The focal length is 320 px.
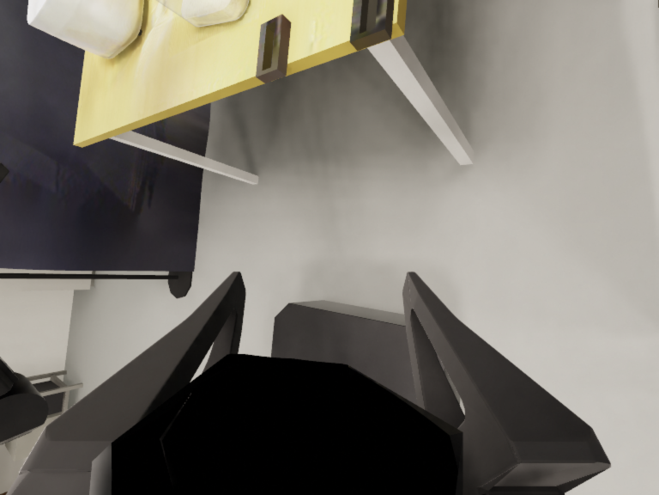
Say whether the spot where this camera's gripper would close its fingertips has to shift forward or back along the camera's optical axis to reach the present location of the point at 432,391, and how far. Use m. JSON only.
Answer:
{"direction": "back", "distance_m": 0.021}

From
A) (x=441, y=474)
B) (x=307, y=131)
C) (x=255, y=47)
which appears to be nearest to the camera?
(x=441, y=474)

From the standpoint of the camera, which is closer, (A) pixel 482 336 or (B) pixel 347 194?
(A) pixel 482 336

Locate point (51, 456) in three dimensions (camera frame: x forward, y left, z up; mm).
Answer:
(60, 53, -40)

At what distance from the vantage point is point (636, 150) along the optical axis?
0.819 meters

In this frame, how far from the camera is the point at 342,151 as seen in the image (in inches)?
52.97

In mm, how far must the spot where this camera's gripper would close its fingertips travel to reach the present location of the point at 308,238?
1281

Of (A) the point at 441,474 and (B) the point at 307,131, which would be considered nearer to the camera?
(A) the point at 441,474

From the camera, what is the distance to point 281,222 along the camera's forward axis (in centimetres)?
151.6

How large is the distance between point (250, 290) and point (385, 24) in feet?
4.518

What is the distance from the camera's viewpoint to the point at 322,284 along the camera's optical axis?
4.423ft

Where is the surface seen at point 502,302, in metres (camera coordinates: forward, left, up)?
(0.962, -0.521, -0.164)

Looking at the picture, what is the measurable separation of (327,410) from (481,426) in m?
0.070

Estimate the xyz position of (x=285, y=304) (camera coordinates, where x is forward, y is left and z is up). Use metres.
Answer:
(1.457, 0.202, -0.261)

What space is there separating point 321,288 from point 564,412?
1291 millimetres

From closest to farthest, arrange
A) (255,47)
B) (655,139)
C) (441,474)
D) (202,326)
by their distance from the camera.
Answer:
(441,474), (202,326), (255,47), (655,139)

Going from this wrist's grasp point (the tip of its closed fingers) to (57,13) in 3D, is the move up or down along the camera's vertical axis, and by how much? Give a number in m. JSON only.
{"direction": "up", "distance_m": 0.549}

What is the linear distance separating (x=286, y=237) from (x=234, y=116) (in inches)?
32.33

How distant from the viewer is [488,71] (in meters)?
1.040

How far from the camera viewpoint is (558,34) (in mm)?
938

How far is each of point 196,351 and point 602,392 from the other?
1088mm

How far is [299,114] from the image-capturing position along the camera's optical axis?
1505mm

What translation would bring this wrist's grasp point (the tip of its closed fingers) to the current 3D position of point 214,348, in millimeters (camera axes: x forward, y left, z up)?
(-15, 41, -24)

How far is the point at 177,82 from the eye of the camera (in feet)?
2.340

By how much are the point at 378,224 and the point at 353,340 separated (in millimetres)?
463

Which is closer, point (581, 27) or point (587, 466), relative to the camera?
point (587, 466)

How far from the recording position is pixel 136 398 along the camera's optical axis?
7.2 cm
